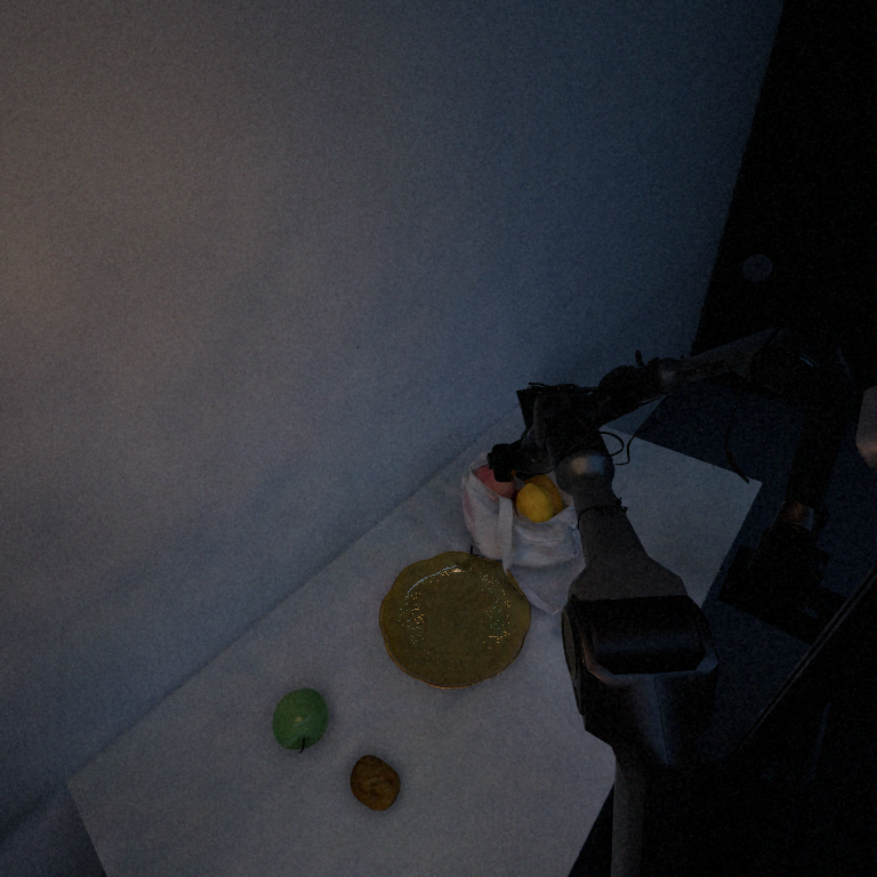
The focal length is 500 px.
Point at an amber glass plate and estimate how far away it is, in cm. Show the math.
Location: (450, 643)
Endpoints: (384, 644), (525, 595)
Apparent span = sqrt((525 - 384)^2 + (644 - 595)^2) = 149 px
Physical span: about 24.5 cm
Distance from the camera = focal length * physical span / apparent span = 500 * 24.5 / 149 = 82.2 cm
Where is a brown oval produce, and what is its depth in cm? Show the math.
Location: (373, 787)
Endpoints: (353, 769), (396, 798)
Apparent span = sqrt((396 - 353)^2 + (798 - 769)^2) = 52 px
Physical span: about 6.6 cm
Distance from the camera = focal length * physical span / apparent span = 500 * 6.6 / 52 = 63.5 cm
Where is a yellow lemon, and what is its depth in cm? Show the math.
Location: (532, 495)
Endpoints: (534, 484), (534, 522)
Apparent span = 522 - 484 = 38 px
Physical span: about 6.7 cm
Distance from the camera = focal length * physical span / apparent span = 500 * 6.7 / 38 = 88.2 cm
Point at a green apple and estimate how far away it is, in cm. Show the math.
Location: (300, 715)
Endpoints: (274, 710), (327, 728)
Apparent span = sqrt((327 - 274)^2 + (728 - 710)^2) = 56 px
Physical span: about 7.7 cm
Distance from the camera = focal length * physical span / apparent span = 500 * 7.7 / 56 = 68.8 cm
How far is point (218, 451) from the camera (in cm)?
69.5
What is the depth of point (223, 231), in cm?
59.4
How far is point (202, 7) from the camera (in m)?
0.500
